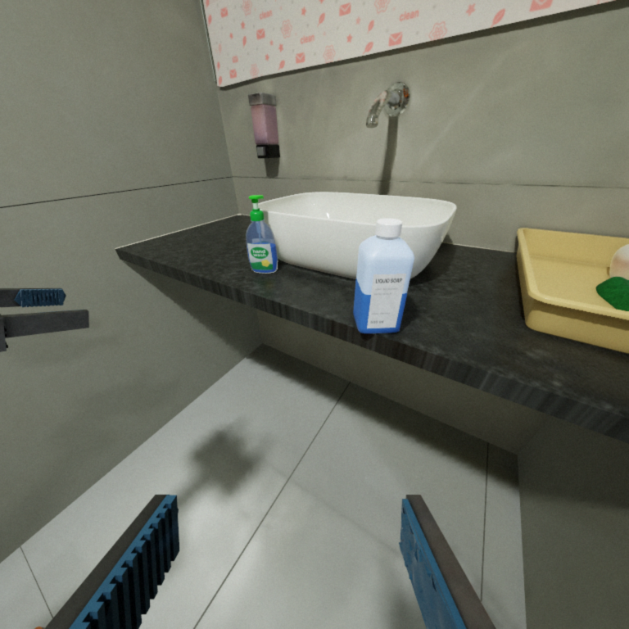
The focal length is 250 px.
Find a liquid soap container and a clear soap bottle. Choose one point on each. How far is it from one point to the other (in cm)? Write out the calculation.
Liquid soap container: at (377, 254), depth ≈ 31.9 cm
Clear soap bottle: at (264, 253), depth ≈ 55.6 cm
Gap in the image plane ≈ 20.3 cm
Depth gap = 55.6 − 31.9 = 23.7 cm
Straight-line distance = √(gap in the image plane² + depth gap²) = √(20.3² + 23.7²) = 31.2 cm
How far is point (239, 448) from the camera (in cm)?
101.3
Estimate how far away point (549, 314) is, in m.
0.361
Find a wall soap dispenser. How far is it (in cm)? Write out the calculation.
Location: (268, 119)
Edge pixels: (253, 132), (277, 130)
Apparent span = √((277 − 253)² + (132 − 130)²) = 24 px
Physical span ≈ 7.9 cm
Distance from the camera = focal length × physical span ÷ apparent span = 250 × 7.9 ÷ 24 = 82.3 cm
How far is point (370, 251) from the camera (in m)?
0.324
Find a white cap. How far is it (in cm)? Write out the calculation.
Location: (386, 224)
Edge pixels: (376, 228), (402, 228)
Apparent span = 402 − 376 = 26 px
Physical span ≈ 3.2 cm
Distance from the camera = focal length × physical span ÷ apparent span = 250 × 3.2 ÷ 26 = 30.8 cm
